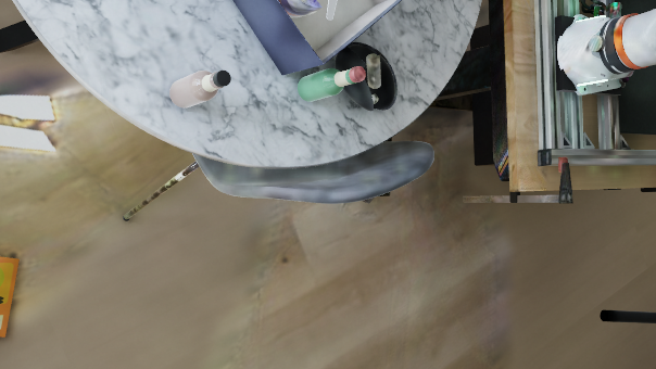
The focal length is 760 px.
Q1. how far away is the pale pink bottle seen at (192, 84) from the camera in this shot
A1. Roughly 4 feet from the viewpoint.

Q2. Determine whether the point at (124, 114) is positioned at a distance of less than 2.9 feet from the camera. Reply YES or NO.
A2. NO

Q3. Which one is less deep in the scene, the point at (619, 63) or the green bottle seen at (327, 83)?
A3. The green bottle seen at (327, 83) is nearer.

